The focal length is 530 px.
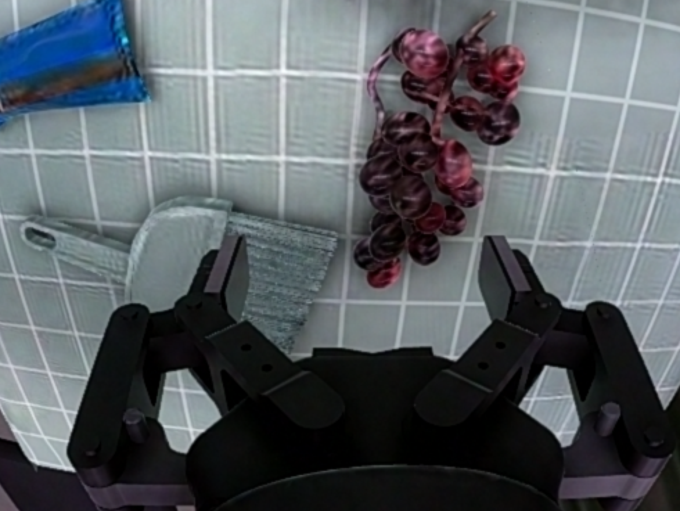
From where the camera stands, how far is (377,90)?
263 mm

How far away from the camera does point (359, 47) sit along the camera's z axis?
251 millimetres

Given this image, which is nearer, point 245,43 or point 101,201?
point 245,43

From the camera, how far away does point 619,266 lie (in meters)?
0.324

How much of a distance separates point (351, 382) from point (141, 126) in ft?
0.696

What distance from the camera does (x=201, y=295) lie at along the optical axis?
15.2 cm

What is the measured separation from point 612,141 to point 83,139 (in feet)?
1.010

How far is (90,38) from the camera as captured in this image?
23.1cm

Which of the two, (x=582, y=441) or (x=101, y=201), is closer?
(x=582, y=441)

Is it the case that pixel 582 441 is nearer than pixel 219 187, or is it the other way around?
pixel 582 441

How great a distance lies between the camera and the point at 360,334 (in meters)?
0.352

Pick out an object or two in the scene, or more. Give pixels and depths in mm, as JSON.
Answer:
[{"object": "dark red grapes", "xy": [417, 154], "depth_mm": 248}, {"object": "blue pouch", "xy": [76, 61], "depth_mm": 235}]

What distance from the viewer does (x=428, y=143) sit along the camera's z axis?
9.79 inches

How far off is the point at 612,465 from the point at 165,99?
0.853 ft

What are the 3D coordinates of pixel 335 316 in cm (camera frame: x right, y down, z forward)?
(-0.3, 4.0, 34.4)

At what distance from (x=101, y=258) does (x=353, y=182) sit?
0.162 metres

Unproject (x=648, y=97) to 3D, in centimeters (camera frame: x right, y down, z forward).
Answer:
(17.9, -8.7, 26.0)

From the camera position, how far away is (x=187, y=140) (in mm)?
278
